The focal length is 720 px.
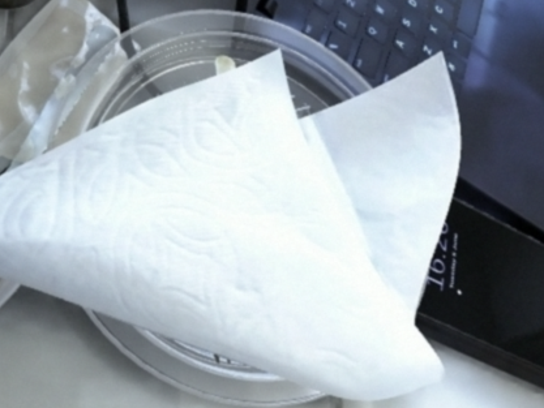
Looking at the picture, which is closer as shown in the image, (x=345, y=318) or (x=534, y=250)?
(x=345, y=318)

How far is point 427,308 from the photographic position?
0.35 meters

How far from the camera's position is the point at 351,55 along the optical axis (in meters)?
0.39

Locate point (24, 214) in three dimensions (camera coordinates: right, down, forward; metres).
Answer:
(-0.081, 0.003, 0.235)

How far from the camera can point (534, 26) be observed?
0.49 metres

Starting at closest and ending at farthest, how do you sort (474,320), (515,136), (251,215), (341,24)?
(251,215) < (474,320) < (341,24) < (515,136)

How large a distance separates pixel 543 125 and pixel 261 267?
0.26 meters

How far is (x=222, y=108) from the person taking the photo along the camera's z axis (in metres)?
0.28

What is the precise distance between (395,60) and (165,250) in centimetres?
21.2

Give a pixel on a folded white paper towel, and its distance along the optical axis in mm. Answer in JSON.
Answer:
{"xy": [332, 256], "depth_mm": 306}

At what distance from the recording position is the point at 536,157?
43.6 centimetres

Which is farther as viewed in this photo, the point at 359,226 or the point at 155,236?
the point at 359,226

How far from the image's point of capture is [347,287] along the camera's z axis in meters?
0.31

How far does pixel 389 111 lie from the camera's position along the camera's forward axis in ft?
1.10

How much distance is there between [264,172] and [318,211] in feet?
0.11

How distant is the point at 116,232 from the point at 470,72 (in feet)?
0.90

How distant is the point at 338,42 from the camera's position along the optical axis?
39.1 cm

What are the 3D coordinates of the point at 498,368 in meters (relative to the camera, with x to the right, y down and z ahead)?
(0.119, 0.086, 0.376)
